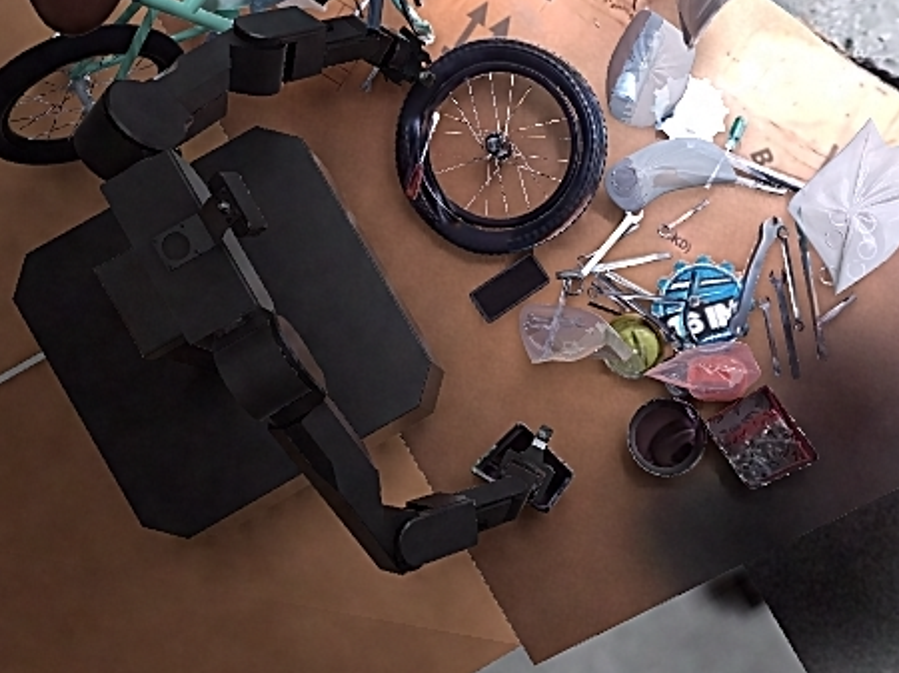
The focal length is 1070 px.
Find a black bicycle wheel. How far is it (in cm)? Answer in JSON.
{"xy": [584, 178], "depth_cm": 216.7}
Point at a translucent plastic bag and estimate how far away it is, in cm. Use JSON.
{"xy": [640, 174], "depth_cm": 215.5}
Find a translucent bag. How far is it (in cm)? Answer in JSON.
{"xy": [562, 334], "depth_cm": 219.3}
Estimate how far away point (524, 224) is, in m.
2.220
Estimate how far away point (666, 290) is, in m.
2.247
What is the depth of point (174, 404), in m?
1.965
